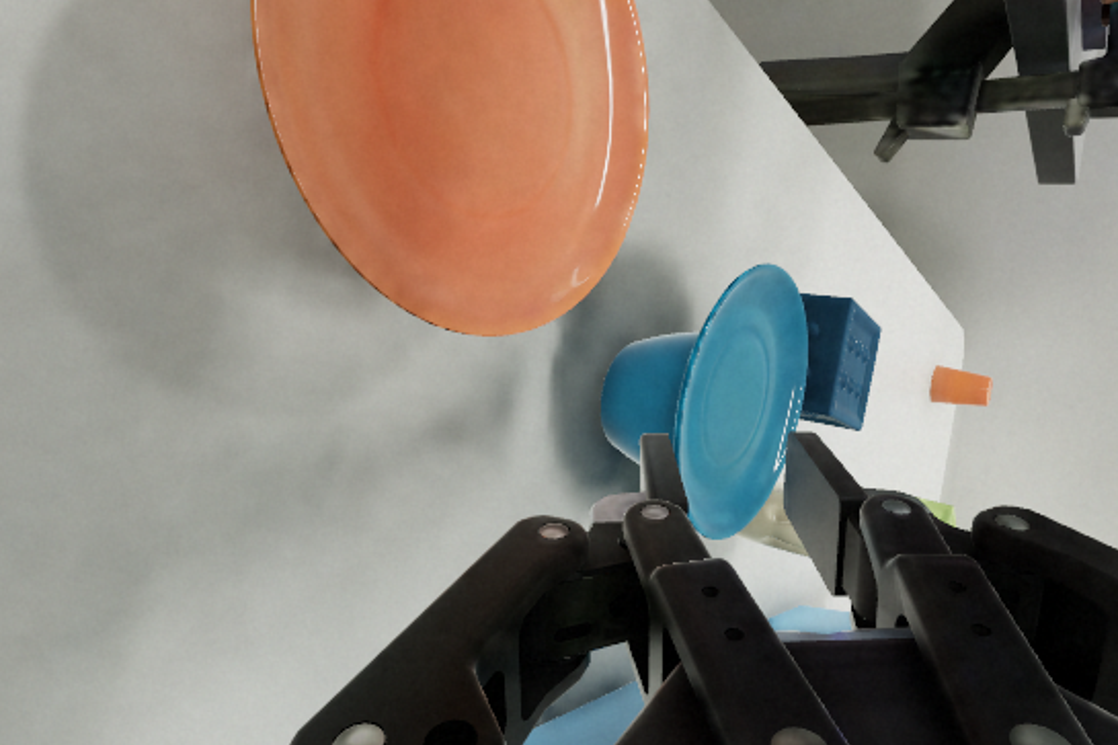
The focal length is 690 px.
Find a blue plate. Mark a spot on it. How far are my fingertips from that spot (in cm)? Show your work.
Where the fingertips would meet: pixel (726, 467), depth ≈ 17.2 cm
Blue plate: pixel (731, 417), depth ≈ 24.8 cm
Ahead = object depth - fingertip depth = 24.8 - 17.2 = 7.6 cm
Right of the fingertips ≈ 1.4 cm
Down from the fingertips ≈ -0.4 cm
Total distance = √(ahead² + right² + down²) = √(7.6² + 1.4² + (-0.4)²) = 7.7 cm
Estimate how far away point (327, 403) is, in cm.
16.7
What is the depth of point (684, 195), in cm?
28.8
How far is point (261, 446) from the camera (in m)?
0.15
